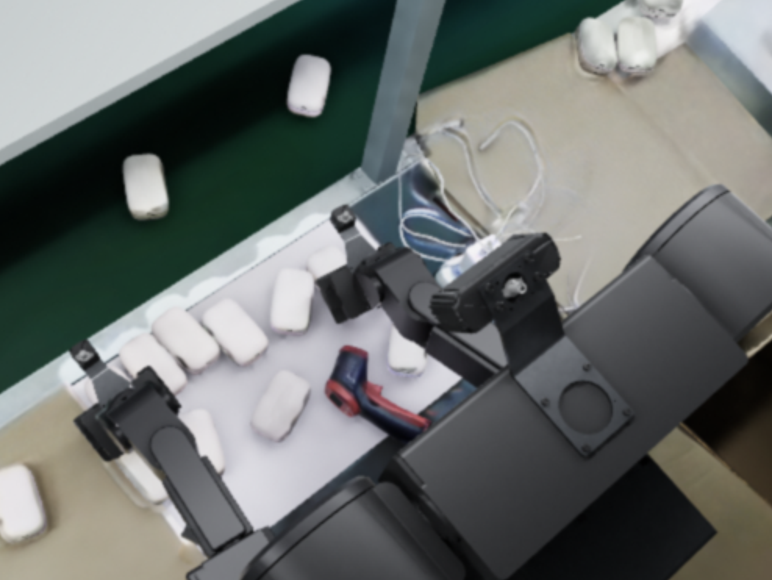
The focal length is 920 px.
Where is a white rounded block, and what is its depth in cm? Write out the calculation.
Position in the image: (286, 386)
Edge pixels: (264, 434), (297, 375)
Size in the image = sqrt((297 - 264)^2 + (434 - 375)^2) = 68 px
Physical size: about 9.3 cm
Distance = focal length * physical size / size in the image = 920 * 9.3 / 68 = 125.8 cm
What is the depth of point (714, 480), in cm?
140.0
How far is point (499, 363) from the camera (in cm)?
108.6
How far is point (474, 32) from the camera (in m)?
1.520
